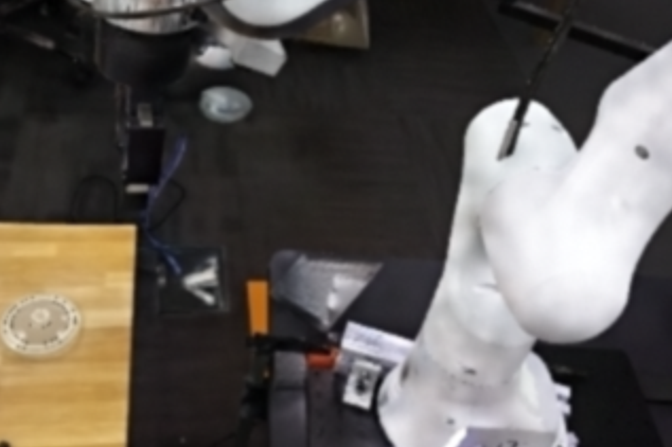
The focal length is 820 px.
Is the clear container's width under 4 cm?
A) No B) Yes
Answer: A
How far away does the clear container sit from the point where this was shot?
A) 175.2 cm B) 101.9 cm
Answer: B
